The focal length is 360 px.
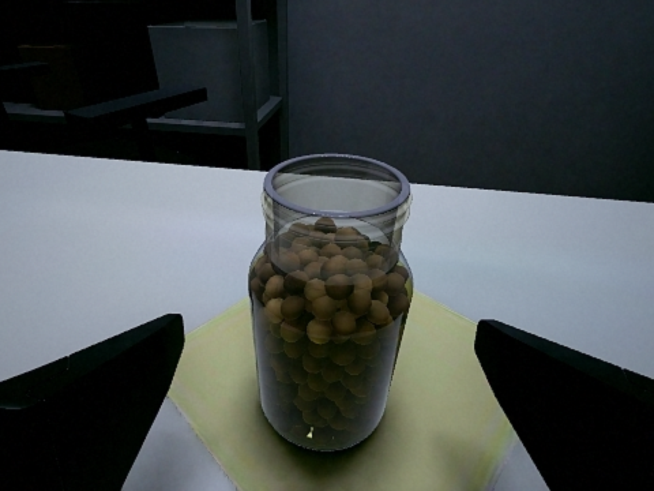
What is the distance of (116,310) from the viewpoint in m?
0.166

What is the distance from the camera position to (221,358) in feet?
0.483

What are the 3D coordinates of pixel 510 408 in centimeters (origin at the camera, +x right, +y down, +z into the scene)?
(4.5, 4.0, 9.5)

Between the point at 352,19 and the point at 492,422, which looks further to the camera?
the point at 352,19

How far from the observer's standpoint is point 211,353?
0.148 meters

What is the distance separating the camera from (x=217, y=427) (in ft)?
0.406

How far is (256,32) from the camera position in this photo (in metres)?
1.093

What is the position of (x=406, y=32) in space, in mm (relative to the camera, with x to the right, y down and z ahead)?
(254, -699, 1228)

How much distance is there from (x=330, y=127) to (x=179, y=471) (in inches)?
56.05

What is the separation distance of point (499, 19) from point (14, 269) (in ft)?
4.630

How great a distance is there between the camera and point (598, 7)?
1.147 meters

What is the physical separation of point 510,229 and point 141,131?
0.644 meters

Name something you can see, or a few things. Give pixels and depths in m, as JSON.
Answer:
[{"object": "clear jar", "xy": [331, 304], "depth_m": 0.086}]

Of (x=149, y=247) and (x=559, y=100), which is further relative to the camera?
(x=559, y=100)

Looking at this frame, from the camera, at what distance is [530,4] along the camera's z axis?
115.8 centimetres

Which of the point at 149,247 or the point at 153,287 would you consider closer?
the point at 153,287

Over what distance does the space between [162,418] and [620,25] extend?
1.556 meters

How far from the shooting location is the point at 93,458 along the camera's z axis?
0.215 ft
